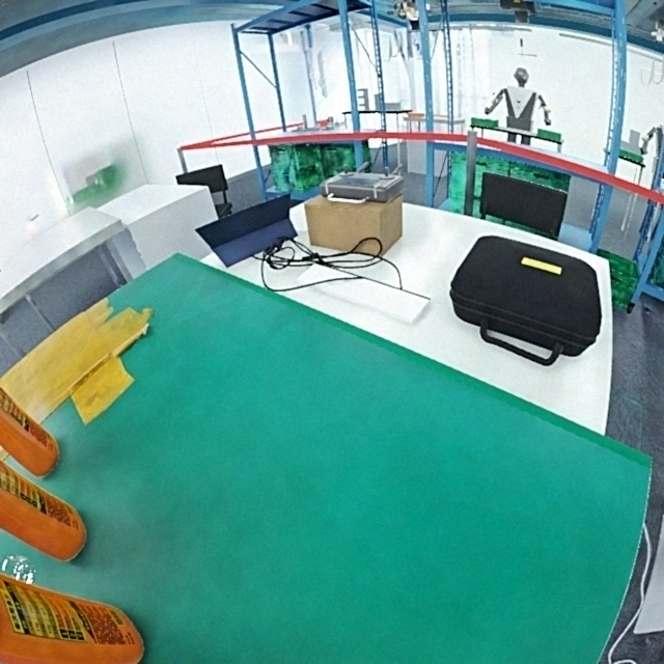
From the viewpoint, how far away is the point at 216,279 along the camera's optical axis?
72.9 cm

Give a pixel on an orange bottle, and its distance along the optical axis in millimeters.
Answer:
(25, 433), 314 millimeters

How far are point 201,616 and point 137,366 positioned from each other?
445 millimetres

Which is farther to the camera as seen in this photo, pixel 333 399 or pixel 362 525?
pixel 333 399

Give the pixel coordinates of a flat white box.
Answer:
[382,295]

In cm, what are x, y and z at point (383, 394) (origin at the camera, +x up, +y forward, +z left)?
(-8.6, 43.3, -7.0)

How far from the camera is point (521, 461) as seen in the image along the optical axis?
0.325 m

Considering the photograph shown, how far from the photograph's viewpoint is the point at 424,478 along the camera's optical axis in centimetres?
33.4

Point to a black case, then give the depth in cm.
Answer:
(549, 292), 43.7 cm

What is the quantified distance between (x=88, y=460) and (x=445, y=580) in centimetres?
51.4

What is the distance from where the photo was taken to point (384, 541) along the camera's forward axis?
28.6 centimetres

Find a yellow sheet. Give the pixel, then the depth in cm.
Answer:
[39, 389], 49.8 cm

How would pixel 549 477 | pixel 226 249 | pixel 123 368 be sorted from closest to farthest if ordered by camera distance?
1. pixel 549 477
2. pixel 123 368
3. pixel 226 249

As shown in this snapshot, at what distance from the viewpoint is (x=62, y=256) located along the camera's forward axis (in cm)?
107.6

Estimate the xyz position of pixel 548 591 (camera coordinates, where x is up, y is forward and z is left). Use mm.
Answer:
(-267, 202, -222)

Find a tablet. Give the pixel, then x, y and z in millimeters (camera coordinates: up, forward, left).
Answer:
(250, 221), at (274, 754, 202)

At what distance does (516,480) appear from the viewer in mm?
308

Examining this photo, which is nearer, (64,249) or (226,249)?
(226,249)

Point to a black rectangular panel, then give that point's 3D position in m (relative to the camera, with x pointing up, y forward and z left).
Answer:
(501,197), at (0.601, 1.224, -0.758)

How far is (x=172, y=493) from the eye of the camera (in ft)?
1.123

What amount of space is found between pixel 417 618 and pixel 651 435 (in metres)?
1.536

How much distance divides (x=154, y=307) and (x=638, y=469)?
37.52 inches

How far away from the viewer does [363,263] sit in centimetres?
73.2
